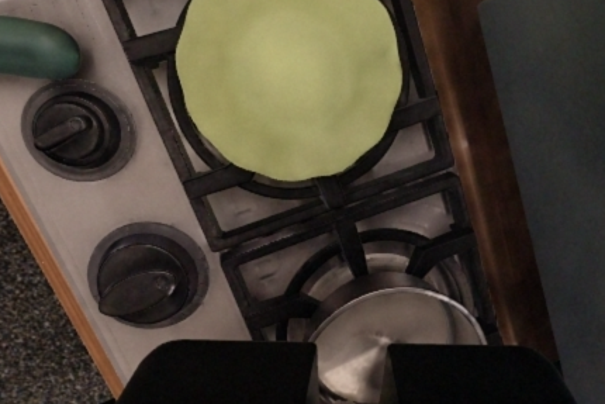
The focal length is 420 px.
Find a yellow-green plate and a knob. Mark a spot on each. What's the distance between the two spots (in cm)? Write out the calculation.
Yellow-green plate: pixel (249, 49), depth ≈ 18.3 cm
Knob: pixel (79, 138), depth ≈ 18.8 cm
Gap in the image plane ≈ 8.7 cm
Depth gap = 18.8 − 18.3 = 0.5 cm
Distance = √(gap in the image plane² + depth gap²) = √(8.7² + 0.5²) = 8.7 cm
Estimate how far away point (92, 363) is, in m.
0.770
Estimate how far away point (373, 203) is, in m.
0.224
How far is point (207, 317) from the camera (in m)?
0.229
